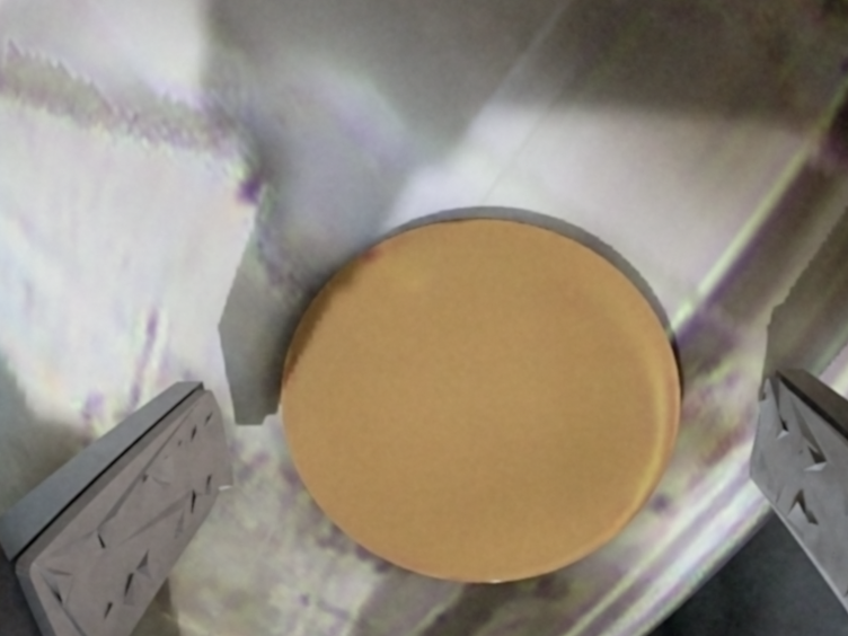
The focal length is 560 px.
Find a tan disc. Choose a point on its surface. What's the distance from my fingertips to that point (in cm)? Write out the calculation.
Where the fingertips would meet: pixel (488, 437), depth ≈ 7.0 cm
Tan disc: pixel (508, 342), depth ≈ 7.3 cm
Ahead = object depth - fingertip depth = 7.3 - 7.0 = 0.3 cm
Right of the fingertips ≈ 0.3 cm
Down from the fingertips ≈ -1.2 cm
Total distance = sqrt(ahead^2 + right^2 + down^2) = sqrt(0.3^2 + 0.3^2 + (-1.2)^2) = 1.3 cm
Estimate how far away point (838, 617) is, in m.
0.247
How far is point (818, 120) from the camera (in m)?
0.063
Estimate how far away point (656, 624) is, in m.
0.095
